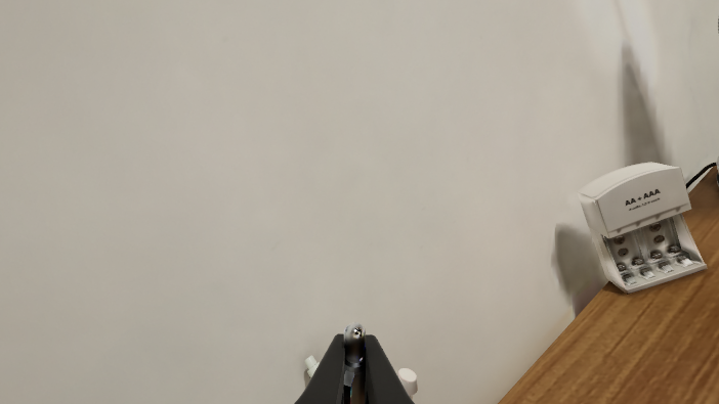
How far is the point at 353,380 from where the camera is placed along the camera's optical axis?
0.09 meters

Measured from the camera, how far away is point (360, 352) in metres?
0.09

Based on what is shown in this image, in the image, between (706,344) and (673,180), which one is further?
(673,180)

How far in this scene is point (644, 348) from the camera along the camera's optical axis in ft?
0.83

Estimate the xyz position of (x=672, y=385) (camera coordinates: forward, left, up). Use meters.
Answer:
(0.225, -0.216, -0.126)

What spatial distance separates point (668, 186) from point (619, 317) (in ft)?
0.39

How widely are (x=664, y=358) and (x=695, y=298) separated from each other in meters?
0.07

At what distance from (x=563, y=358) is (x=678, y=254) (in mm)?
152

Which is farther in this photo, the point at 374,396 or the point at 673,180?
the point at 673,180

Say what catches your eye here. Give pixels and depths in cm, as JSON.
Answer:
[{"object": "white battery charger", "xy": [649, 215], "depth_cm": 27.6}]

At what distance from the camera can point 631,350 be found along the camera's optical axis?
0.26 m

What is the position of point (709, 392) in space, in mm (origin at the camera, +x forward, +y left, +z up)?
(213, -227, -124)

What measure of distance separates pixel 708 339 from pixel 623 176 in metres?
0.13

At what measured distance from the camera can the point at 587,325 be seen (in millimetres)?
291

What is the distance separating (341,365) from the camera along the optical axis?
0.261ft

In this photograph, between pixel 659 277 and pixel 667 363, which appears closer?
pixel 667 363

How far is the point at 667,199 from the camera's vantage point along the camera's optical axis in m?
0.27

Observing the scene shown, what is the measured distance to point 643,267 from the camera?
30.6 centimetres
